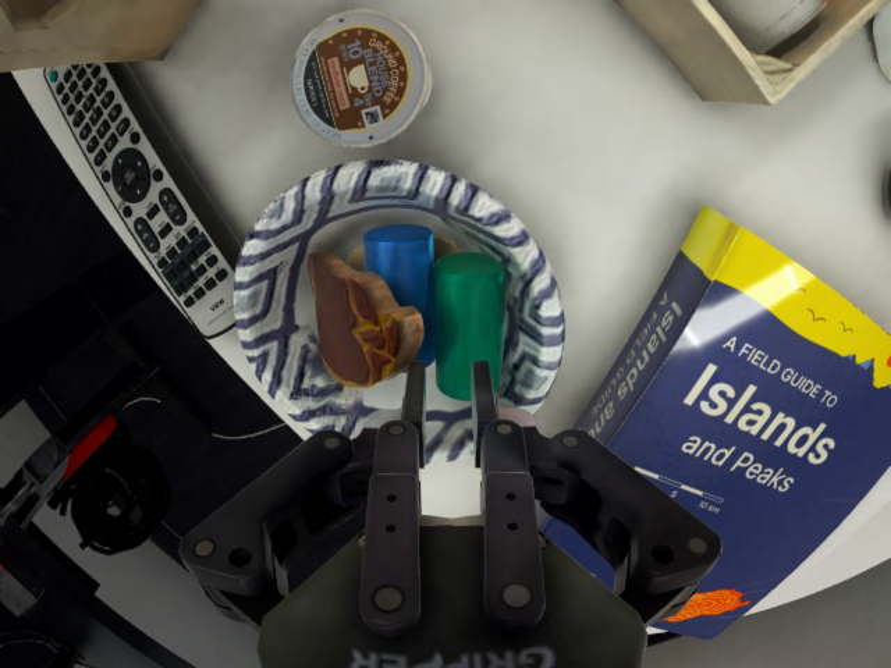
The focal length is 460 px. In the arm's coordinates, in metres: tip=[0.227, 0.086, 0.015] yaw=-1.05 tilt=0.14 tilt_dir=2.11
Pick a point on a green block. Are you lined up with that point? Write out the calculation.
Green block: at (455, 277)
Where the gripper would land: (455, 356)
Offset right in the picture ≈ 0.000 m
Offset up in the picture ≈ 0.036 m
Picture right, in the arm's axes = (cos(yaw), sin(yaw)) = (cos(-1.05), sin(-1.05)) = (0.498, -0.867)
Picture up, in the arm's axes = (-sin(yaw), cos(yaw)) = (0.867, 0.498)
Move = offset right × picture right + offset up × picture up = 0.000 × (0.498, -0.867) + 0.036 × (0.867, 0.498) = (0.031, 0.018) m
New position = tip + move = (0.227, 0.086) + (0.031, 0.018) = (0.258, 0.104) m
Distance to move = √(0.031² + 0.018²) = 0.036 m
Lined up (within 0.02 m)? 0.036 ≥ 0.02, so no
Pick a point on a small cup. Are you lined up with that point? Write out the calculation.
Small cup: at (375, 77)
Where the gripper would land: (455, 356)
Offset right in the picture ≈ -0.027 m
Offset up in the picture ≈ 0.111 m
Picture right, in the arm's axes = (cos(yaw), sin(yaw)) = (cos(-1.05), sin(-1.05)) = (0.498, -0.867)
Picture up, in the arm's axes = (-sin(yaw), cos(yaw)) = (0.867, 0.498)
Move = offset right × picture right + offset up × picture up = -0.027 × (0.498, -0.867) + 0.111 × (0.867, 0.498) = (0.083, 0.079) m
New position = tip + move = (0.227, 0.086) + (0.083, 0.079) = (0.310, 0.165) m
Distance to move = √(0.083² + 0.079²) = 0.115 m
Lined up (within 0.02 m)? 0.115 ≥ 0.02, so no
